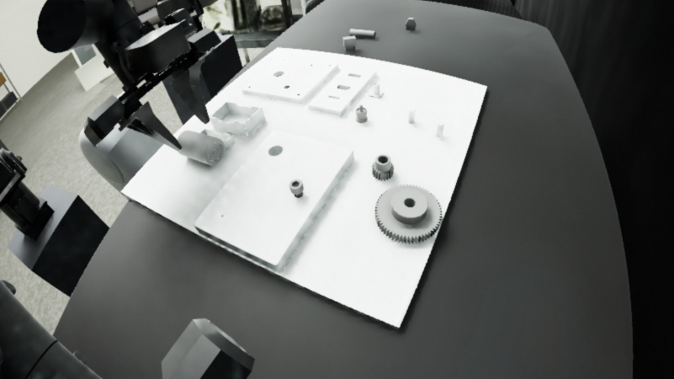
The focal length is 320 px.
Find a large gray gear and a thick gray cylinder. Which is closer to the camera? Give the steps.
Large gray gear: pixel (409, 222), depth ≈ 28.2 cm
Thick gray cylinder: pixel (189, 141), depth ≈ 33.9 cm
Depths: 28.2 < 33.9
Closer to the camera: large gray gear
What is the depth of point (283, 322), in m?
0.257
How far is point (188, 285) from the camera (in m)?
0.279
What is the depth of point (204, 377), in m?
0.123
